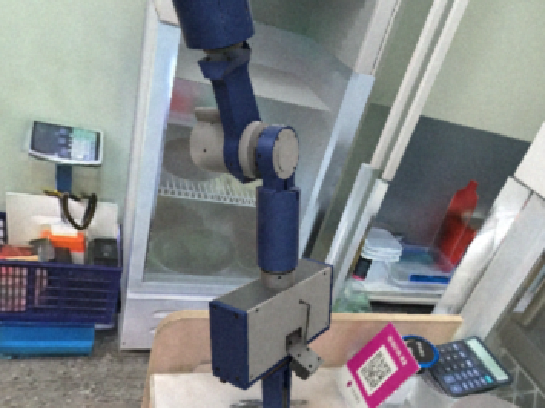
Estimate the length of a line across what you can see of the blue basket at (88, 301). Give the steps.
Real span ≈ 46.2 cm
Edges: (43, 320), (50, 192)
Span in the image = √((50 - 43)² + (320 - 192)²) = 128 px
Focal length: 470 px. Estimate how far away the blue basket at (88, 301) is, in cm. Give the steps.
Depth = focal length × real span / span in the image = 470 × 46.2 / 128 = 169.6 cm
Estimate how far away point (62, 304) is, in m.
1.678
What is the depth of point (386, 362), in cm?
83.4
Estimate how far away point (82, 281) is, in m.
1.635
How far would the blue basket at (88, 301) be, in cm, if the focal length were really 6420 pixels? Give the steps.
Depth = focal length × real span / span in the image = 6420 × 46.2 / 128 = 2317.2 cm
